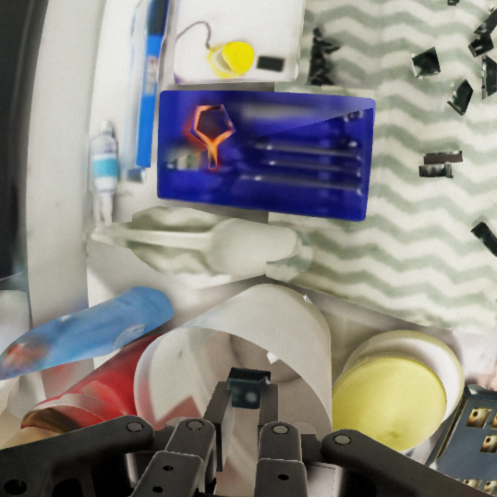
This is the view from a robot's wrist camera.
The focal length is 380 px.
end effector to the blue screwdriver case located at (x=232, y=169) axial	6.7 centimetres.
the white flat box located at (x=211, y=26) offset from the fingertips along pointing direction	5.5 centimetres.
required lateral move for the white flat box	Left.
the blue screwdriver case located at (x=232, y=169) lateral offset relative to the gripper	Left 1.5 centimetres.
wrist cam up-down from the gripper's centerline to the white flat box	Up 19.3 centimetres.
